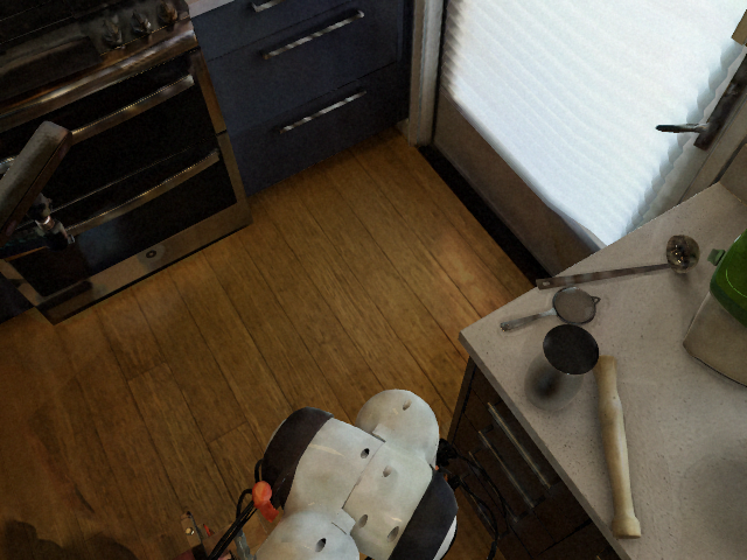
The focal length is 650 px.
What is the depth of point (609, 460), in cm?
97.8
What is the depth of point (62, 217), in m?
1.797
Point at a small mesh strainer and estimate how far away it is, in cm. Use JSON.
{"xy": [579, 313], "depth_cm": 111.8}
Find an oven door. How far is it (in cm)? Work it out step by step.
Position in the image: (195, 205)
Edges: (15, 287), (239, 172)
Apparent span = √((239 - 15)² + (287 - 172)²) = 252 px
Real span ≈ 74.1 cm
Depth = focal length · real span / apparent span = 650 · 74.1 / 252 = 191.1 cm
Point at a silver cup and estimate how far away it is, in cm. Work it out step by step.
Position in the image: (549, 376)
Edges: (536, 354), (583, 381)
Apparent span = √((583 - 536)² + (381 - 354)²) = 54 px
Real span ≈ 7.8 cm
Depth = focal length · real span / apparent span = 650 · 7.8 / 54 = 93.9 cm
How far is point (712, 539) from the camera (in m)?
0.947
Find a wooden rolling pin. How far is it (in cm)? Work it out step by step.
Position in the image: (607, 372)
Edges: (604, 354), (627, 538)
Apparent span = √((627 - 604)² + (538 - 354)²) = 185 px
Real span ≈ 27.9 cm
Depth = focal length · real span / apparent span = 650 · 27.9 / 185 = 98.0 cm
